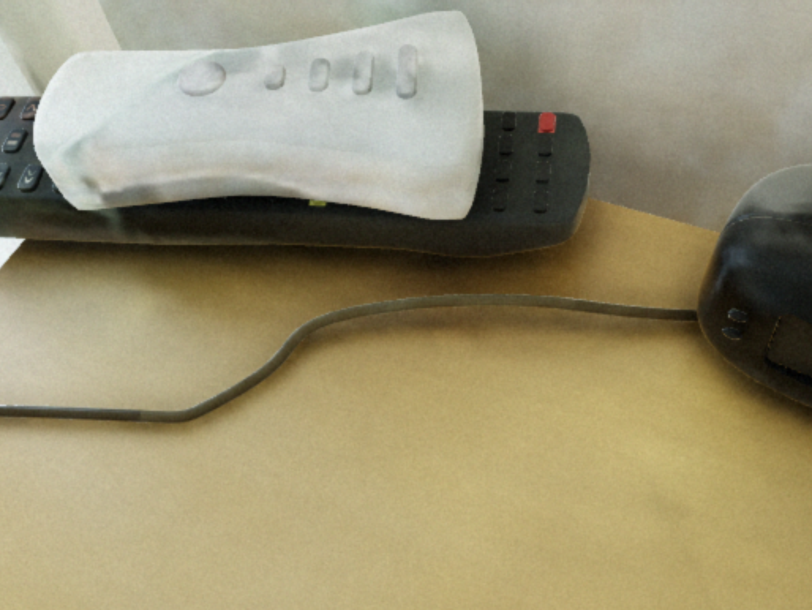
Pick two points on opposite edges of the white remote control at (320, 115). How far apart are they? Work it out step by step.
Real size ≈ 12.6 cm
Edge pixels: (36, 115), (483, 115)
Size in the image = 483 - 36 = 447 px
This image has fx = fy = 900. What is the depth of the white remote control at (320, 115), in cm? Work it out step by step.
Depth = focal length * real size / size in the image = 900 * 12.6 / 447 = 25.4 cm
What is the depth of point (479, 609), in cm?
22.6
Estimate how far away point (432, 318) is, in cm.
27.3
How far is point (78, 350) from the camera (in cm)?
27.0
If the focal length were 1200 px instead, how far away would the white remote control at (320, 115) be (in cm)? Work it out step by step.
Depth = focal length * real size / size in the image = 1200 * 12.6 / 447 = 33.8 cm
